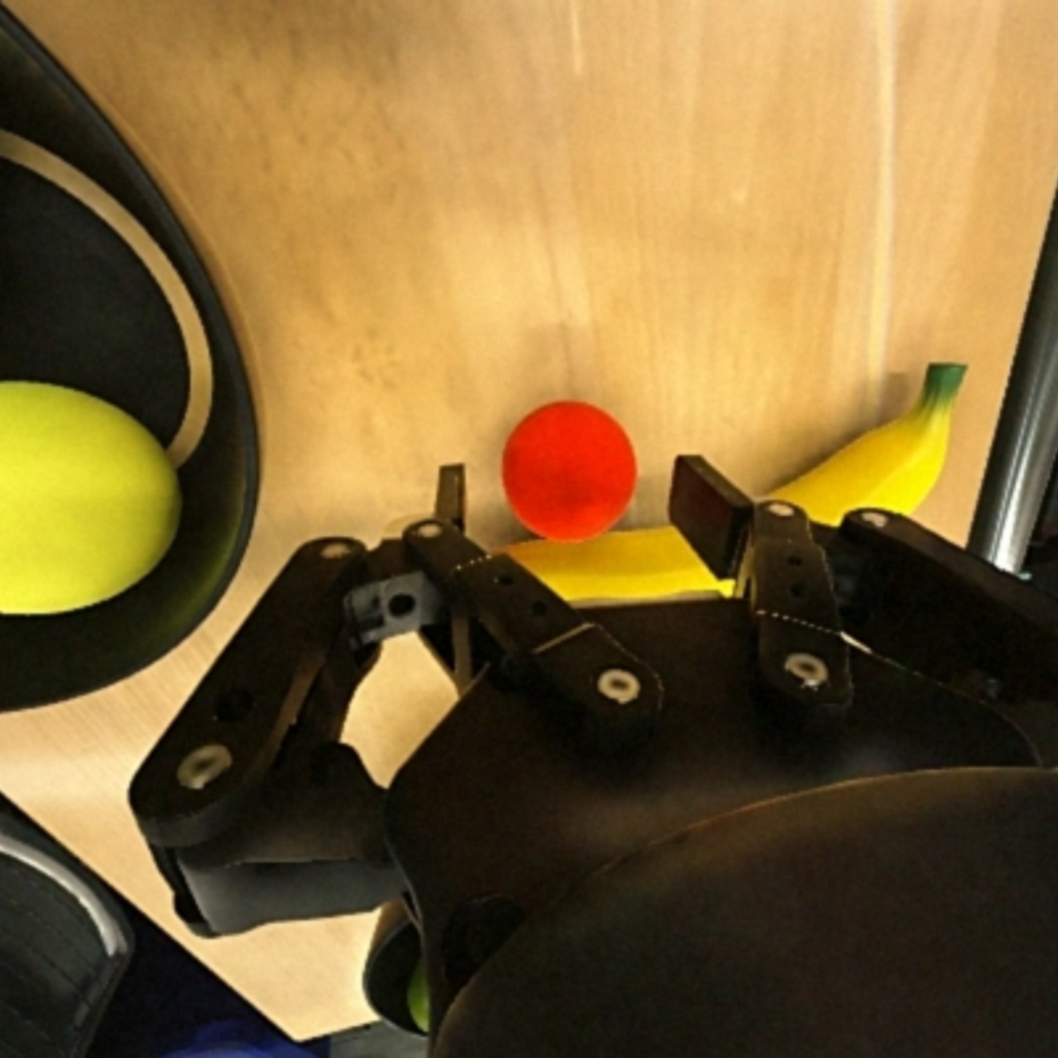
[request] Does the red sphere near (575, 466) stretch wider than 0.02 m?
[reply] yes
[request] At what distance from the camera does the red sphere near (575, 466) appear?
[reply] about 146 mm
